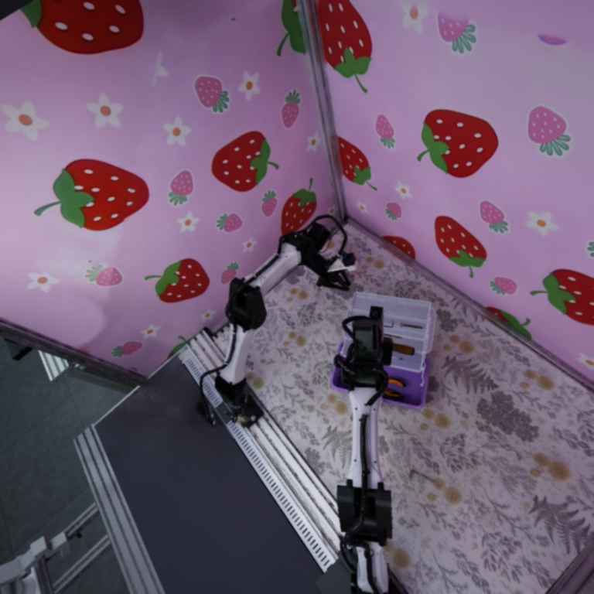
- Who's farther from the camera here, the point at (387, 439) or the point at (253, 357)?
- the point at (253, 357)
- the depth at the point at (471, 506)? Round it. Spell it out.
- eighty-five centimetres
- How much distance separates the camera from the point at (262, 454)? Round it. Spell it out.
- one hundred two centimetres
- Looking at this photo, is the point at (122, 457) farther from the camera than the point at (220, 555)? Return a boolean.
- true
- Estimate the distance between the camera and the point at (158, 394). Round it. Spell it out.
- one hundred twenty centimetres
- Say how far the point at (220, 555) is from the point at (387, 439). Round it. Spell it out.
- fifty-seven centimetres
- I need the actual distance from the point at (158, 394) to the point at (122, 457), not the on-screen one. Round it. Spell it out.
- twenty-three centimetres
